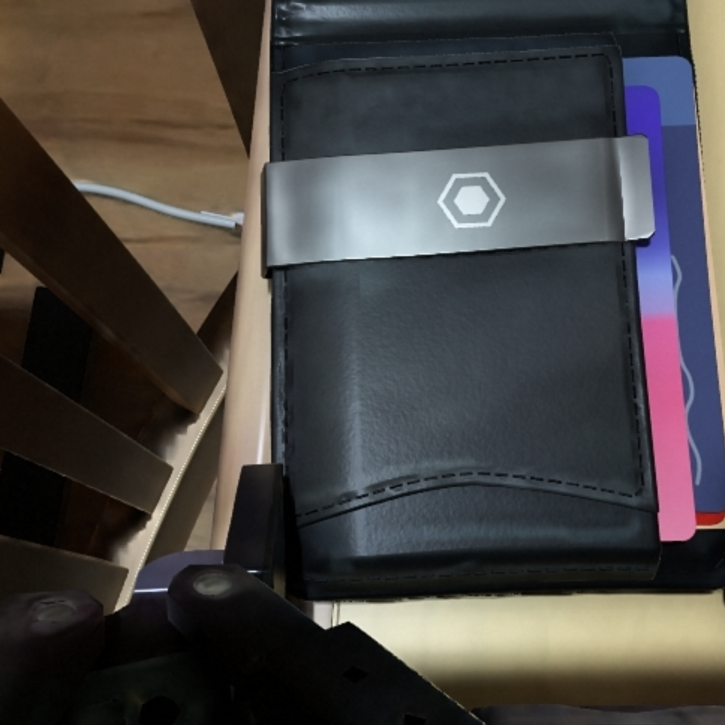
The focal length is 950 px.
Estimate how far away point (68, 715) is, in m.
0.11
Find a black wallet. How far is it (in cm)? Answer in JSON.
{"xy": [435, 211], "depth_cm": 17.0}
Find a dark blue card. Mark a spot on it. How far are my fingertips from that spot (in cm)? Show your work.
Where the fingertips would meet: pixel (498, 491), depth ≈ 17.2 cm
Dark blue card: pixel (679, 135), depth ≈ 17.5 cm
Ahead = object depth - fingertip depth = 17.5 - 17.2 = 0.3 cm
Right of the fingertips ≈ 3.4 cm
Down from the fingertips ≈ -6.5 cm
Straight-line distance = √(ahead² + right² + down²) = √(0.3² + 3.4² + (-6.5)²) = 7.3 cm
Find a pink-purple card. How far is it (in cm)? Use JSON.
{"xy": [667, 346], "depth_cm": 16.6}
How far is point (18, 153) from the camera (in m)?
0.21
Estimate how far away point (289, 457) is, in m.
0.17
